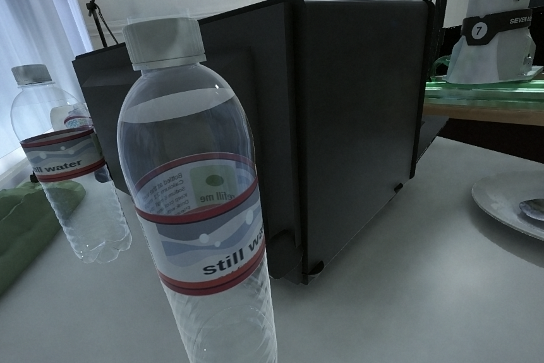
What's the distance between the bottle at (64,147) and the floor lamp at (90,6)? Reply in plain English.
Answer:
The distance is about 57.9in.
How long is the bottle at (64,147) from one end to the other? Reply in plain English.
Answer:
My estimate is 6.8in.
Find the depth of the floor lamp at (90,6). Reply in plain English.
Answer:
Estimated at 51.7in.
What's the distance to the bottle at (64,147) from the camera position? Reply in plain English.
Answer:
Around 9.6in.
